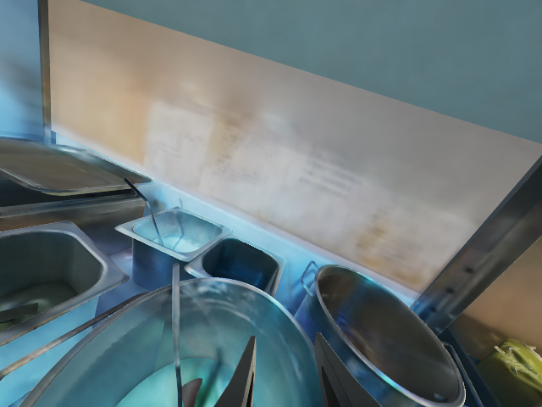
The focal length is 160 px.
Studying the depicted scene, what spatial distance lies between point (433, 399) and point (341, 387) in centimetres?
31.3

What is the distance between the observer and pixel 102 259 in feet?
0.785

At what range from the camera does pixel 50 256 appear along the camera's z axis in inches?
10.27

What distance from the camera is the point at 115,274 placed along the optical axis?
0.228m

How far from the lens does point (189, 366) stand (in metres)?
0.252

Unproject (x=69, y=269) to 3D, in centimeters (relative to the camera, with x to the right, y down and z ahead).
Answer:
(-33.6, 10.9, 27.3)

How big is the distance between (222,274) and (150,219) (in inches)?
8.34

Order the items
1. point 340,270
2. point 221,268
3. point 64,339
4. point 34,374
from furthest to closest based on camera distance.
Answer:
1. point 221,268
2. point 340,270
3. point 34,374
4. point 64,339

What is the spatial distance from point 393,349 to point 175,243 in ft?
1.718

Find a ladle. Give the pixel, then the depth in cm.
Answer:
(175, 282), 18.5 cm

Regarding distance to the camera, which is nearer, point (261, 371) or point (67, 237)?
point (261, 371)

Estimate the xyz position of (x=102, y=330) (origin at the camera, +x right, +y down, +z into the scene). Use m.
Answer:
(-0.137, 0.103, 0.133)

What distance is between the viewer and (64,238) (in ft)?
0.852

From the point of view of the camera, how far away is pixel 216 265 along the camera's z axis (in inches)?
16.22

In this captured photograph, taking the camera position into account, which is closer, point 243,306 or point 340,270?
point 243,306

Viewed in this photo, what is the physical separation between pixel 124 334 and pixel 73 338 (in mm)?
140

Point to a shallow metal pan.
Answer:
(60, 175)

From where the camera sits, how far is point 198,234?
452mm

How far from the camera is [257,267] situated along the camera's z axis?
0.421 m
